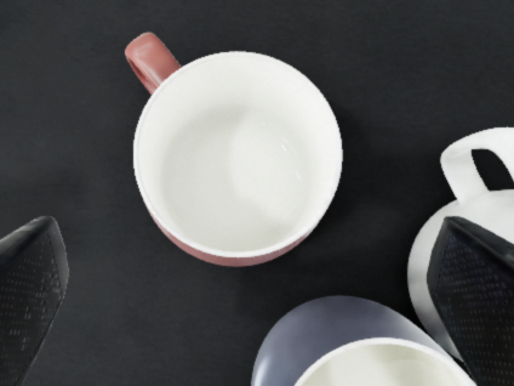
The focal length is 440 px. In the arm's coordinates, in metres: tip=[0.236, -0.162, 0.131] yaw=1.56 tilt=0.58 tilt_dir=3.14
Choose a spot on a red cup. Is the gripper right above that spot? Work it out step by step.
Red cup: at (247, 158)
Spot straight below the gripper: (242, 239)
Offset right in the picture ≈ 0.003 m
Offset up in the picture ≈ 0.046 m
Picture right, in the arm's axes = (cos(yaw), sin(yaw)) = (cos(1.56), sin(1.56)) = (0.011, 1.000)
Picture up, in the arm's axes = (-sin(yaw), cos(yaw)) = (-1.000, 0.011)
Move = offset right × picture right + offset up × picture up = 0.003 × (0.011, 1.000) + 0.046 × (-1.000, 0.011) = (-0.046, 0.004) m
Target = tip + move = (0.236, -0.162) + (-0.046, 0.004) = (0.190, -0.158) m
Length of the move = √((-0.046)² + 0.004²) = 0.046 m
Lined up (within 0.02 m)? 0.046 ≥ 0.02, so no
